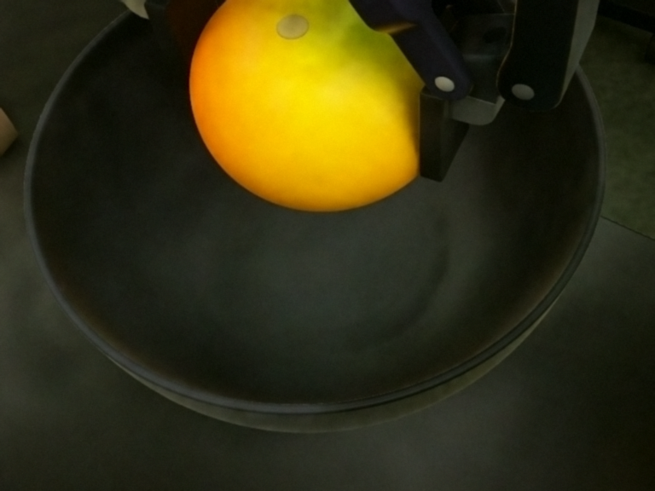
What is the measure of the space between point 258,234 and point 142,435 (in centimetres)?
8.2

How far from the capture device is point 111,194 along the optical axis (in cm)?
28.2

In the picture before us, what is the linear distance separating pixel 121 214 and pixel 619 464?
18.4cm

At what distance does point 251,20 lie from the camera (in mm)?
218

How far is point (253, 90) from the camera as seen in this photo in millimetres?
213

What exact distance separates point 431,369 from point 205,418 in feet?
0.261

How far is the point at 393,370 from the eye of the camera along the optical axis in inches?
10.24

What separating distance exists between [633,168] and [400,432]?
1028 mm

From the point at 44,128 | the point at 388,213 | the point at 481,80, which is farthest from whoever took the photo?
the point at 388,213

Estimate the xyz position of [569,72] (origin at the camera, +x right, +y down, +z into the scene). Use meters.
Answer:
(0.052, -0.037, 0.173)

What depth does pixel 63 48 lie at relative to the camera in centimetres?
37.2

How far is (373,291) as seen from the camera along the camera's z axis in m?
0.285

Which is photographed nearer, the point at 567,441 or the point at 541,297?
the point at 541,297

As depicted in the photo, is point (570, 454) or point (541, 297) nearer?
point (541, 297)

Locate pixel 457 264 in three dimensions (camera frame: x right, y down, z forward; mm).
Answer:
(46, 7, 285)

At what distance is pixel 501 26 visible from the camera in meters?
0.187

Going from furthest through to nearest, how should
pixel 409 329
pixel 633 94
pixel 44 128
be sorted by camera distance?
pixel 633 94, pixel 409 329, pixel 44 128

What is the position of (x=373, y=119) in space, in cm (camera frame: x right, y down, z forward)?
(1.2, -3.3, 21.2)

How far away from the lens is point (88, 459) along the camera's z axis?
0.270 meters

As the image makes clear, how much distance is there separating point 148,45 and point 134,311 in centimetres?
9.4

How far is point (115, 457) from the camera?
0.270 meters

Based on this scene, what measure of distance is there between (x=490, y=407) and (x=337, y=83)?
12.3cm

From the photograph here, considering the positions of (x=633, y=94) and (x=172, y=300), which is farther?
(x=633, y=94)
